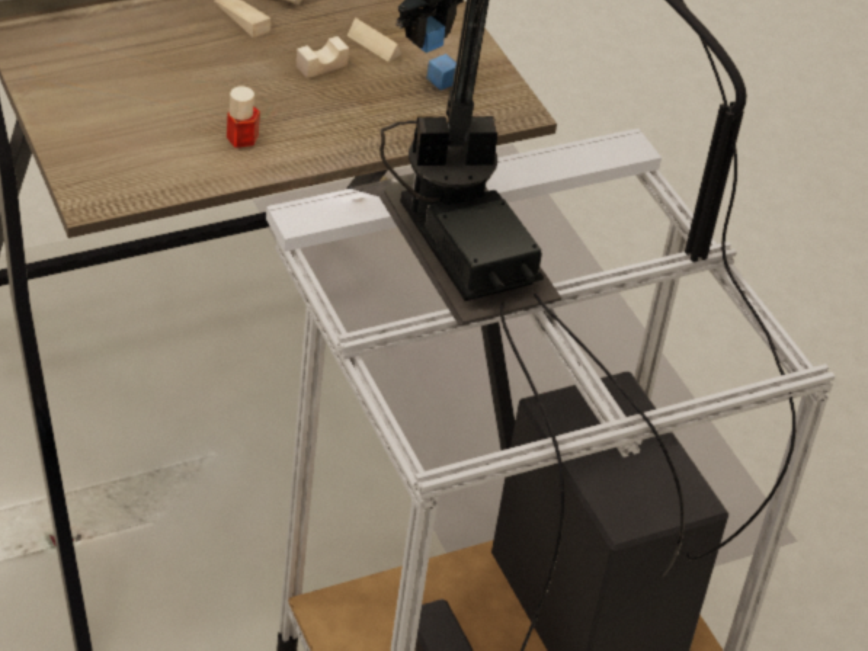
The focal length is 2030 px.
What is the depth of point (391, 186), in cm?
243.6
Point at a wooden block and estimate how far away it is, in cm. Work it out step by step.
Pixel: (339, 51)
Opposite edges: (295, 65), (348, 49)
Size in the image = √((348 - 295)² + (65 - 49)²) = 55 px
True size ≈ 7.2 cm
Depth = focal length · true size / size in the image = 2030 · 7.2 / 55 = 265.7 cm
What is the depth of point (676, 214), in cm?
247.0
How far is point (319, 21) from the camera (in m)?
2.696
